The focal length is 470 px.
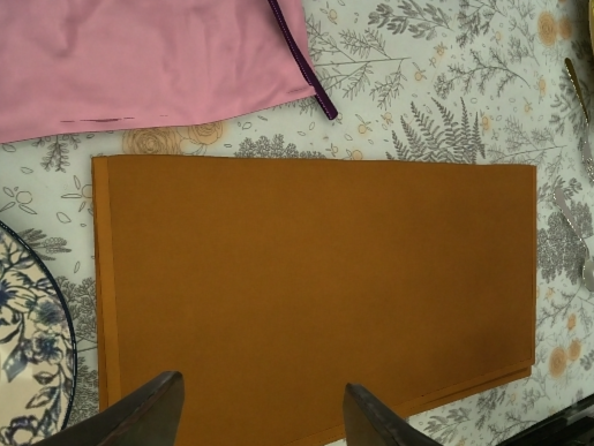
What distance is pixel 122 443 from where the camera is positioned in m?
0.091

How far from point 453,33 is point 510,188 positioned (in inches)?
6.99

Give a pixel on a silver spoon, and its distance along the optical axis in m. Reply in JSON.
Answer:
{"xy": [588, 266], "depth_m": 0.633}

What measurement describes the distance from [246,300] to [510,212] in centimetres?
33.5

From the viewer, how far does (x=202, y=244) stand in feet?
1.088

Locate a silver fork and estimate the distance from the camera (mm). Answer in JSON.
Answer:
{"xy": [587, 153], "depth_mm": 625}

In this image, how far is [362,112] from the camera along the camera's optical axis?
1.364 ft

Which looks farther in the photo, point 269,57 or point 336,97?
point 336,97

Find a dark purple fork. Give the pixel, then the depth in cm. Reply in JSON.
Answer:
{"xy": [308, 77], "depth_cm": 37.6}

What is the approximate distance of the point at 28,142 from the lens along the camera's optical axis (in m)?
0.273

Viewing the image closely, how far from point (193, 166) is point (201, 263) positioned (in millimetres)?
68

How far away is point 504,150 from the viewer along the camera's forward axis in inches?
20.89

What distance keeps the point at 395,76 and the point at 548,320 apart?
1.207 ft

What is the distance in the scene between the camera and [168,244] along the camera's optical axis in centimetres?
31.8

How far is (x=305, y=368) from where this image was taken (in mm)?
384

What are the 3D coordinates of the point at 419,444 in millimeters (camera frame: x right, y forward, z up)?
(24, 94, -44)

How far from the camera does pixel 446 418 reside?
49.0 cm

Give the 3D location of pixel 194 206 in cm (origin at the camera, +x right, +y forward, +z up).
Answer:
(-7.2, 32.8, 1.1)

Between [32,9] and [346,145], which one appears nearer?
[32,9]

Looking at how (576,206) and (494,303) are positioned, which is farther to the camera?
(576,206)
